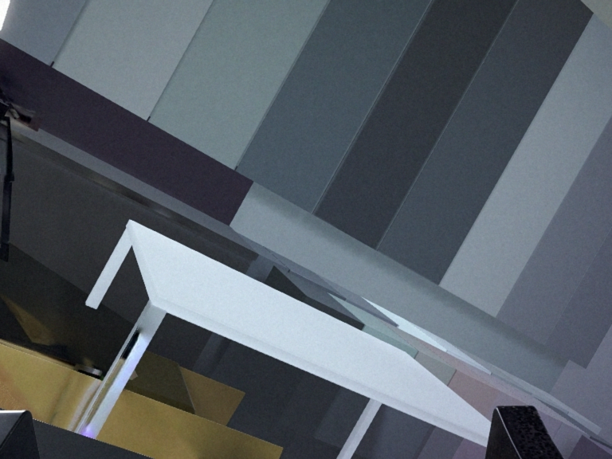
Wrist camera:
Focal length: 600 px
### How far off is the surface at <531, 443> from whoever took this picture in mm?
100 mm.

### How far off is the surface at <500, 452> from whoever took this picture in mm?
107 mm.

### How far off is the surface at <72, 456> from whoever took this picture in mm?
495 mm.

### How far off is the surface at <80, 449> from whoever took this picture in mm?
510 mm.

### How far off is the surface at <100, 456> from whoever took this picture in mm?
517 mm.

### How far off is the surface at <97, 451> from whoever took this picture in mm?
522 mm.

